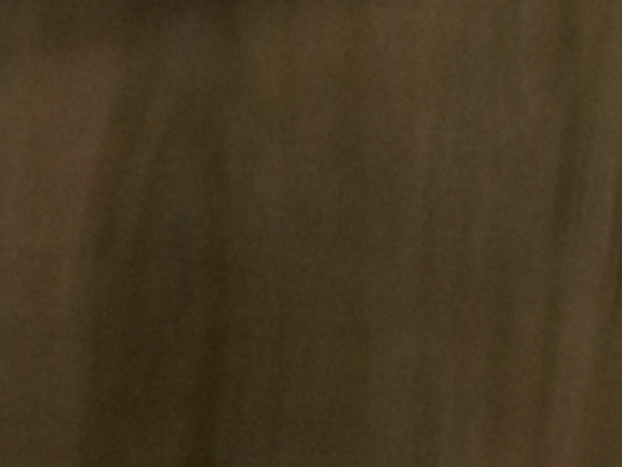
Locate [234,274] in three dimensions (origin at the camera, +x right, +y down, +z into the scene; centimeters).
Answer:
(-2.4, 1.3, 138.6)

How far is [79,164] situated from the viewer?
132.8cm

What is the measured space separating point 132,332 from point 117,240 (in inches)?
1.53

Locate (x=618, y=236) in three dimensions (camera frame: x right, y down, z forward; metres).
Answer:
(0.104, 0.001, 1.460)

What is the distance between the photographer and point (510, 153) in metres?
1.41

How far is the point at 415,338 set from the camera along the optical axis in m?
1.44

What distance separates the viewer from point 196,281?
4.526 ft

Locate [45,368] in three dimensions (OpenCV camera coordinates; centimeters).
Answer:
(-8.4, 4.3, 137.1)

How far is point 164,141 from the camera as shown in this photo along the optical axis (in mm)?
1339

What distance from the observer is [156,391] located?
139.9 cm

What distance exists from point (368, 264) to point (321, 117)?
0.07 m

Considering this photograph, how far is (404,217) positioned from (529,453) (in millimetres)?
133

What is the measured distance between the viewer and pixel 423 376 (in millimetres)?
1455

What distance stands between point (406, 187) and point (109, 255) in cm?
10.6

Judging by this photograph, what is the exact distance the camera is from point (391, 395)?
4.766 ft

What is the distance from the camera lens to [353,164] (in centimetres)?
138.2
